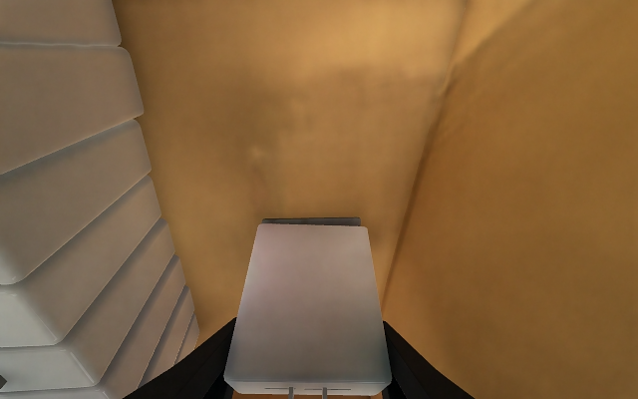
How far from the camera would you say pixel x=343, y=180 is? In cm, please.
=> Roughly 12 cm.
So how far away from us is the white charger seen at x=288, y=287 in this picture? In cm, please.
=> Roughly 10 cm.
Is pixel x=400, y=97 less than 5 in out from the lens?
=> Yes.
